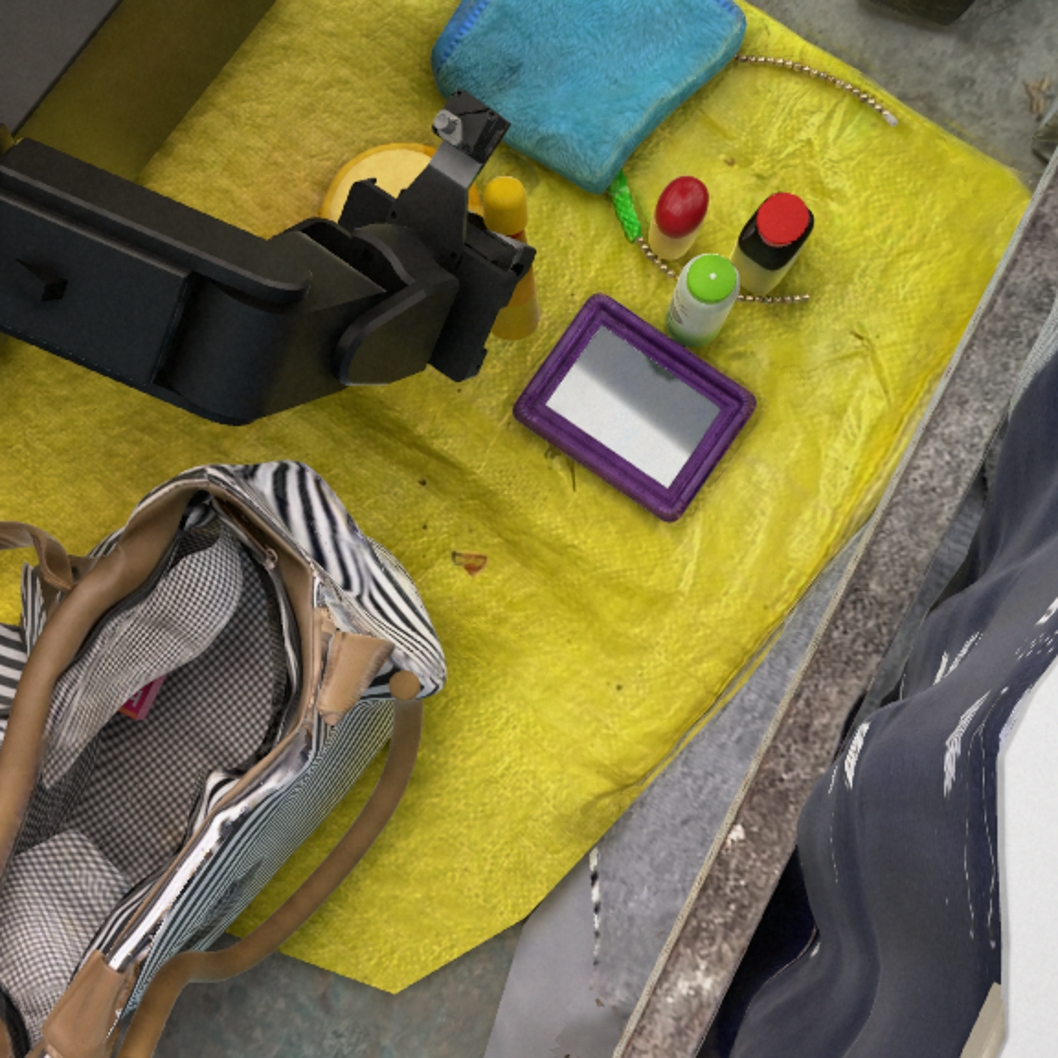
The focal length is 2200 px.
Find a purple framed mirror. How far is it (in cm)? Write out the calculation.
Location: (667, 393)
Edge pixels: (551, 350), (717, 464)
Span in pixels = sqrt((717 - 551)^2 + (464 - 350)^2) = 201 px
Real span: about 11.9 cm
Depth = focal length * real span / span in pixels = 2200 * 11.9 / 201 = 130.2 cm
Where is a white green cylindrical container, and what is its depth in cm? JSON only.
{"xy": [693, 329], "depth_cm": 124.6}
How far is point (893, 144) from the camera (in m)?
1.30
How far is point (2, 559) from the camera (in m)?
1.31
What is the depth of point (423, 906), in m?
1.28
